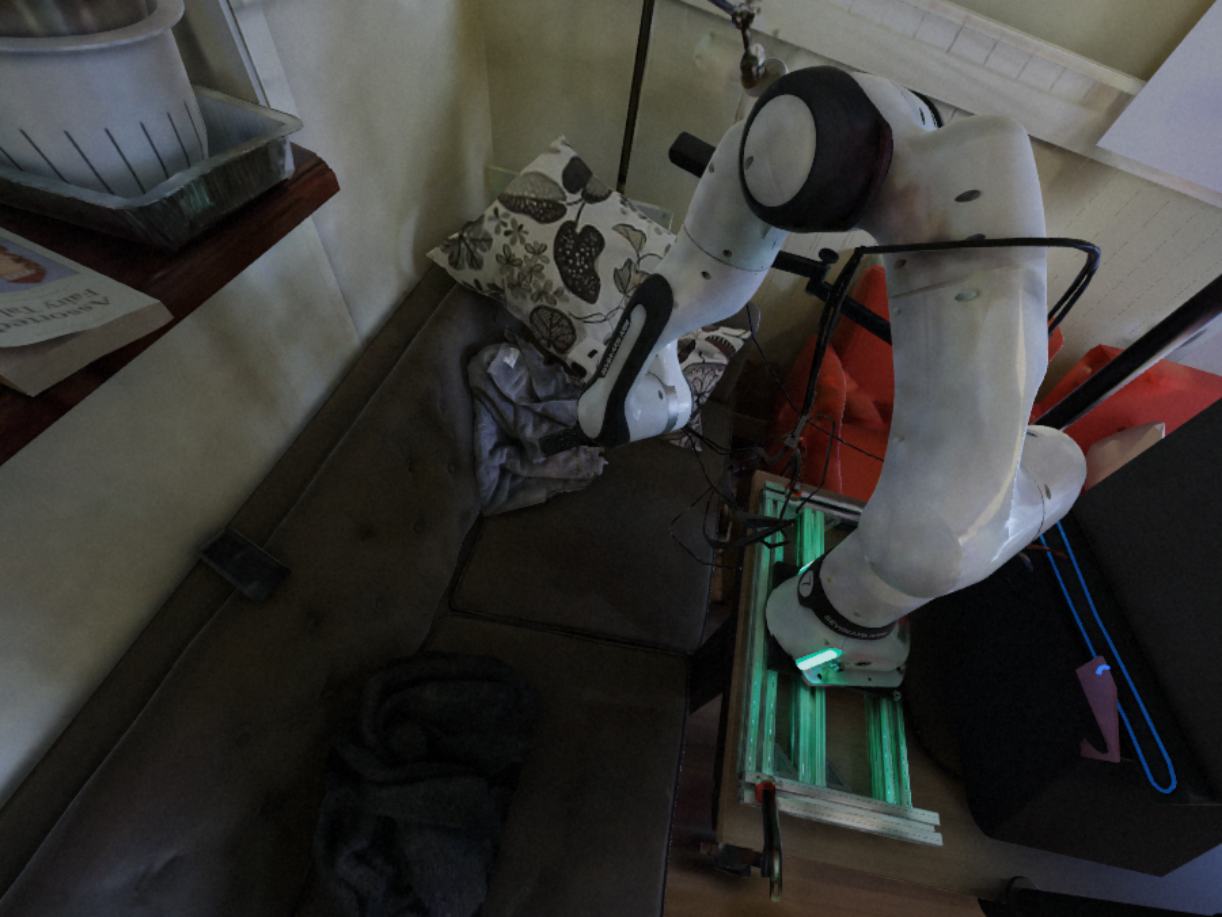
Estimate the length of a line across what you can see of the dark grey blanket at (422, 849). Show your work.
True size ≈ 26.4 cm
Opposite edges: (317, 819), (493, 870)
Apparent size = √((493 - 317)² + (870 - 819)²) = 183 px
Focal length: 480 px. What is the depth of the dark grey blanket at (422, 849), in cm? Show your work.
Depth = focal length · true size / apparent size = 480 · 26.4 / 183 = 69.2 cm
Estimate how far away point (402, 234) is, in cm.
99.6
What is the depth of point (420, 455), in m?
0.945
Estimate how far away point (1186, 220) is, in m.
1.191
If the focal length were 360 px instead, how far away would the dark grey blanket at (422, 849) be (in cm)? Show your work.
Depth = focal length · true size / apparent size = 360 · 26.4 / 183 = 51.9 cm
